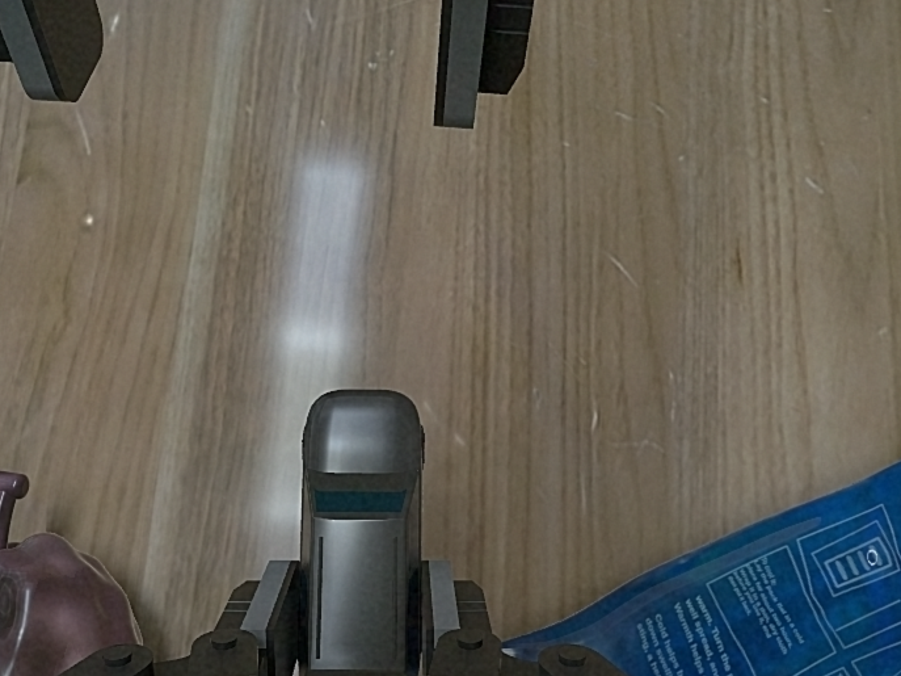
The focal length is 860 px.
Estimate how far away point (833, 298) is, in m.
0.35
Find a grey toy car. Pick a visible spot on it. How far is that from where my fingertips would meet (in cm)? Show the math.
Where the fingertips would meet: at (359, 609), depth ≈ 19.9 cm
Grey toy car: at (384, 515), depth ≈ 19.4 cm
Ahead = object depth − fingertip depth = 19.4 − 19.9 = -0.5 cm
Right of the fingertips ≈ 0.6 cm
Down from the fingertips ≈ -2.2 cm
Total distance = √(ahead² + right² + down²) = √((-0.5)² + 0.6² + (-2.2)²) = 2.3 cm
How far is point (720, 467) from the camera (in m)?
0.34
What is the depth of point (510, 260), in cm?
35.3
